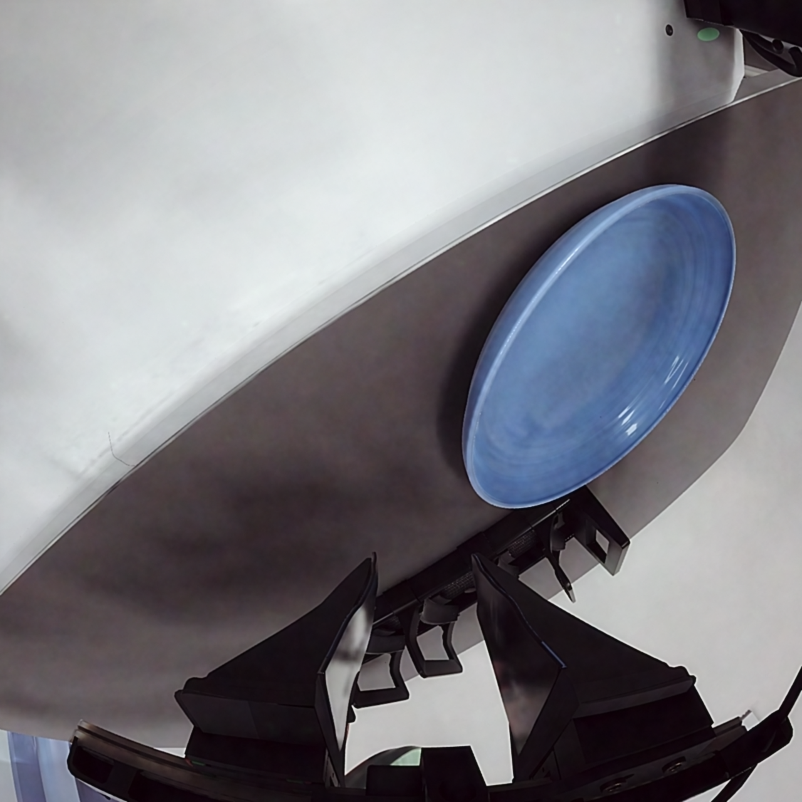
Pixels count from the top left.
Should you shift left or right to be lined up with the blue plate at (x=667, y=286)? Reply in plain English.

Measured against the claw, the blue plate at (x=667, y=286) lies right.

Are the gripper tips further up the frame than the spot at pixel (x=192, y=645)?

Yes.

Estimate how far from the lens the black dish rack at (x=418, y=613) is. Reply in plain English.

In this image, the depth of the black dish rack is roughly 29.9 cm.

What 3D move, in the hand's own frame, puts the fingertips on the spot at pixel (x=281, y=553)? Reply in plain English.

In the gripper's own frame, the offset from the fingertips to the spot at pixel (x=281, y=553) is 7.5 cm left, 5.4 cm down and 6.4 cm forward.

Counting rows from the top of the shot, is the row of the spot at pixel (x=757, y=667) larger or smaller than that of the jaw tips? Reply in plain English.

The row number is larger for the spot at pixel (x=757, y=667).

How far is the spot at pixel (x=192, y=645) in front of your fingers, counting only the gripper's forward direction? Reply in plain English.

The approach depth from the fingertips to the spot at pixel (x=192, y=645) is about 6.6 cm.

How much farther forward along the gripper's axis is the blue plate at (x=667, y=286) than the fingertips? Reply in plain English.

The forward offset of the blue plate at (x=667, y=286) from the gripper's fingertips along the approach axis is 10.0 cm.

